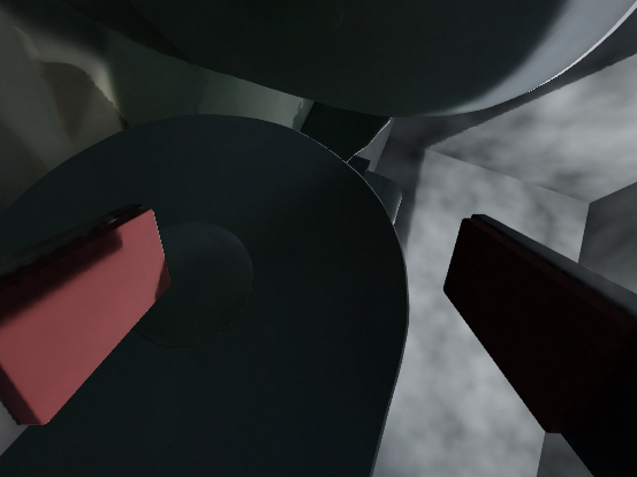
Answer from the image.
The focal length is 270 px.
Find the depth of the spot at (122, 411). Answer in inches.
3.0 inches.
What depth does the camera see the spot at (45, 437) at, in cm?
7.4 centimetres.
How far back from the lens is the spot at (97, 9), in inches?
4.4 inches.
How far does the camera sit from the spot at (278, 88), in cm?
15.5 centimetres.
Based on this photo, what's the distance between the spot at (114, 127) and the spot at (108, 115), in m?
0.006 metres.
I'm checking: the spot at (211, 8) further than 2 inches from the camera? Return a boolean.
True
